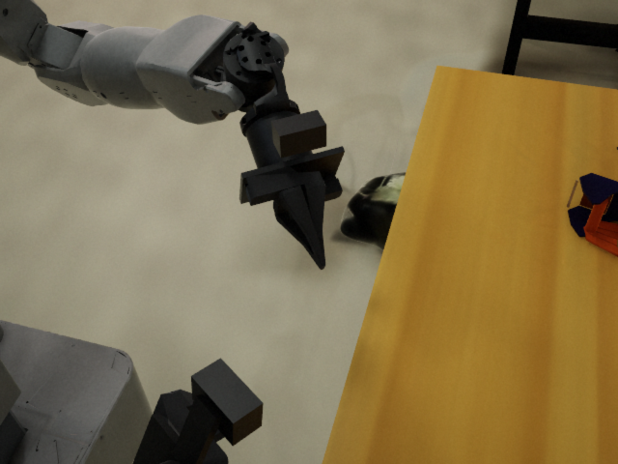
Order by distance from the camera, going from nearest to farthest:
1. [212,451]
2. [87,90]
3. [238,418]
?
1. [238,418]
2. [212,451]
3. [87,90]

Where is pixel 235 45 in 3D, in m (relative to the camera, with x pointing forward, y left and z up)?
(0.668, 0.074, 0.185)

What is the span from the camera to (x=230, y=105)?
2.237 feet

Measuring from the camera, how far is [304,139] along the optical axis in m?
0.57

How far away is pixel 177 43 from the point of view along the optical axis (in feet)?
2.41

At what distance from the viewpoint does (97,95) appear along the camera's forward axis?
2.921 ft

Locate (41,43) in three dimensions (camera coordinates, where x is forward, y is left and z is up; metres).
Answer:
(0.953, 0.380, 0.268)

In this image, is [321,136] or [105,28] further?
[105,28]

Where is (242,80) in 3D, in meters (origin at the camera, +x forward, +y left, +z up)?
(0.661, 0.065, 0.149)

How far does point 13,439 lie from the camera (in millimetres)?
1121

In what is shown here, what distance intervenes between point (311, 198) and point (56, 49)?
1.755ft

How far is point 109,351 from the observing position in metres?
1.26

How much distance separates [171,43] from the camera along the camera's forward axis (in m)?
0.74

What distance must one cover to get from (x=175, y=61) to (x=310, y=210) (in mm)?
231

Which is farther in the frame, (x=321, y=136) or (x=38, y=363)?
(x=38, y=363)

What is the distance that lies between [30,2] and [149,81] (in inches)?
11.18

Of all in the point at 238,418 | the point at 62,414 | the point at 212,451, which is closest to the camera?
the point at 238,418

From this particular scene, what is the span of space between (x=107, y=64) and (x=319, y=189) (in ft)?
1.20

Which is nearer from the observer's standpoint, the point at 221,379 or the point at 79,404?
the point at 221,379

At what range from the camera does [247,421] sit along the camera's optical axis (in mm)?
394

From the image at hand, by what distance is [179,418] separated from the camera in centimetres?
46.6

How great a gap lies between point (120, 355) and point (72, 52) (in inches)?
22.50

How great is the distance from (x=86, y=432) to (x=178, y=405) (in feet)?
2.52
